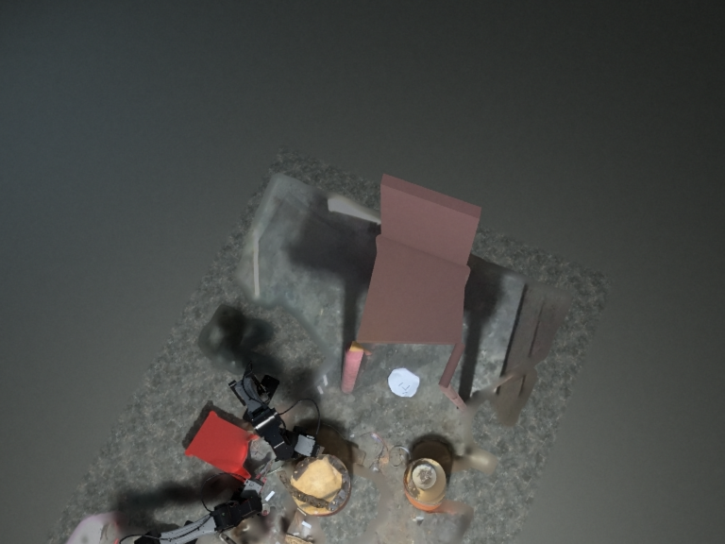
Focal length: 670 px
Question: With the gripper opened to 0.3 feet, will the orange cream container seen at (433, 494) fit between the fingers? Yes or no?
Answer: no

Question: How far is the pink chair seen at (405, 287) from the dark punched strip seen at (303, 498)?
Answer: roughly 2.6 feet

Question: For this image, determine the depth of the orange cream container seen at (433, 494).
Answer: roughly 7.7 feet

